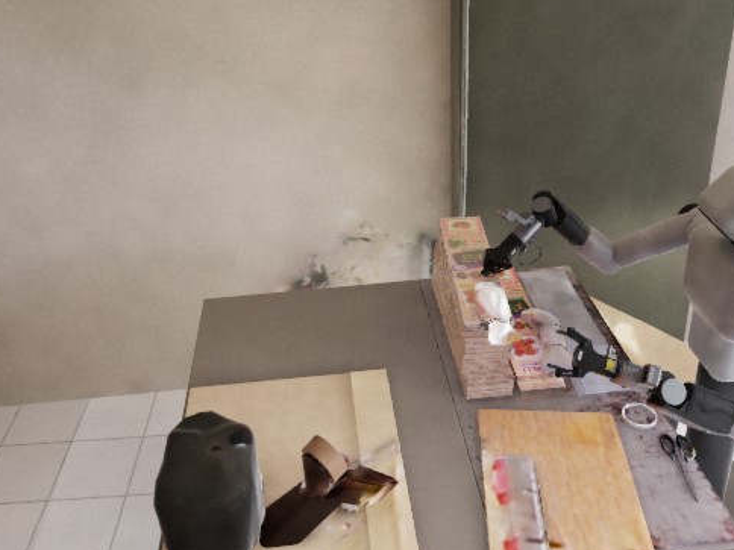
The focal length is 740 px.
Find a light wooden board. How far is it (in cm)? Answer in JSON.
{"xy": [549, 487], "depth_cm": 171.5}
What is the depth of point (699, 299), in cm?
192.7
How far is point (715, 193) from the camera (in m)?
1.789
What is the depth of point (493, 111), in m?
2.709
